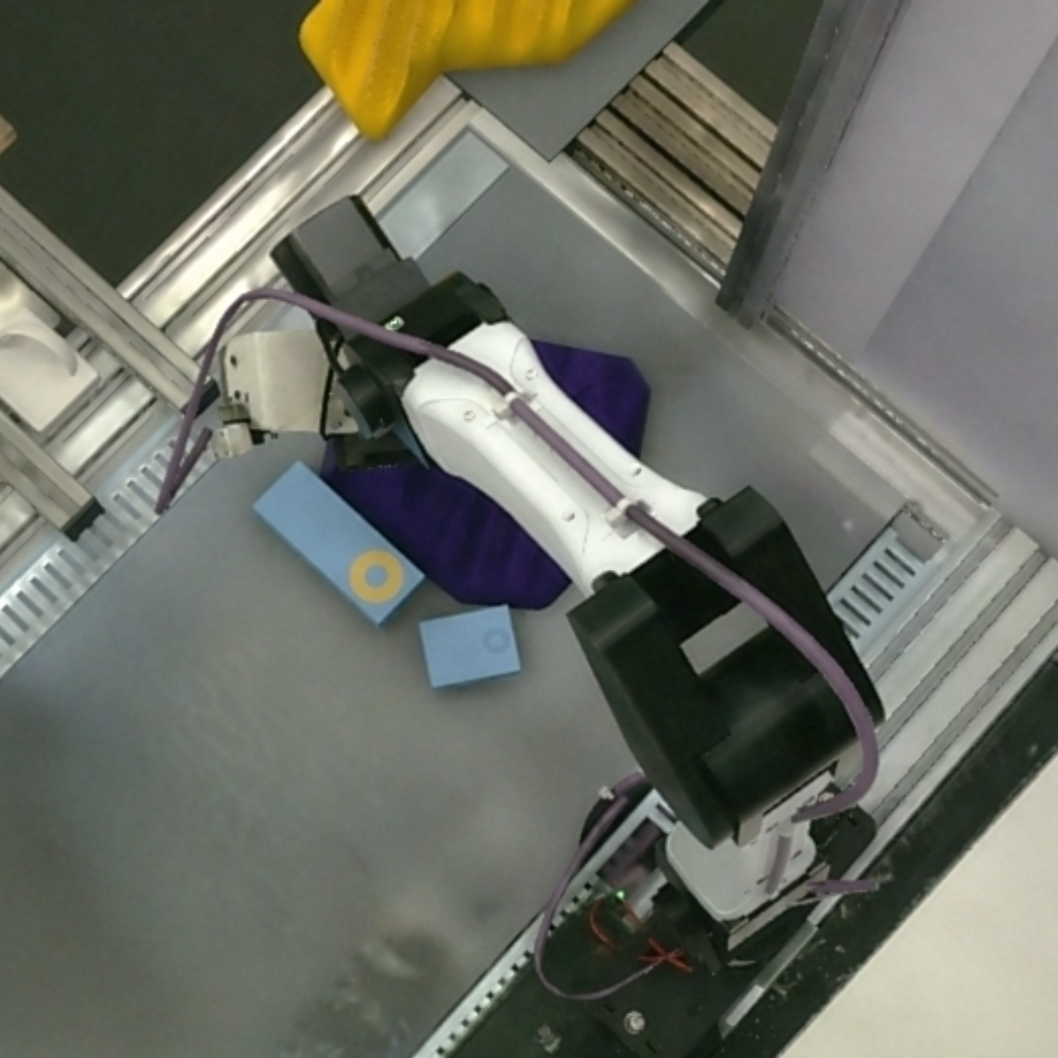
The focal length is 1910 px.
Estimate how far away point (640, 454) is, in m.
1.22
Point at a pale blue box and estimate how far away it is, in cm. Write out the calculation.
Pixel: (381, 571)
Endpoints: (274, 483), (404, 604)
Size in the image = √((404 − 274)² + (604 − 483)²) = 178 px
Physical size ≈ 11.2 cm
Distance from the camera = focal length × physical size ÷ size in the image = 1910 × 11.2 ÷ 178 = 120.2 cm
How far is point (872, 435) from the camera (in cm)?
122.3
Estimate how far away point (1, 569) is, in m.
1.20
